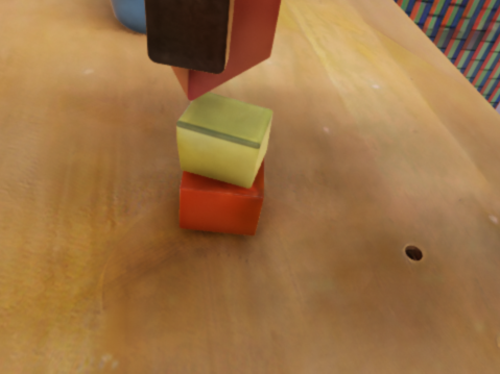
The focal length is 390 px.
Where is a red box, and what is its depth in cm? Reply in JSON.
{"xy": [200, 198], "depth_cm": 17.2}
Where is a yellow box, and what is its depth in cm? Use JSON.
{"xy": [208, 138], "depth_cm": 15.2}
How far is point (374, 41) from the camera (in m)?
0.38
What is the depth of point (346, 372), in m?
0.16
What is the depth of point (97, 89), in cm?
24.4
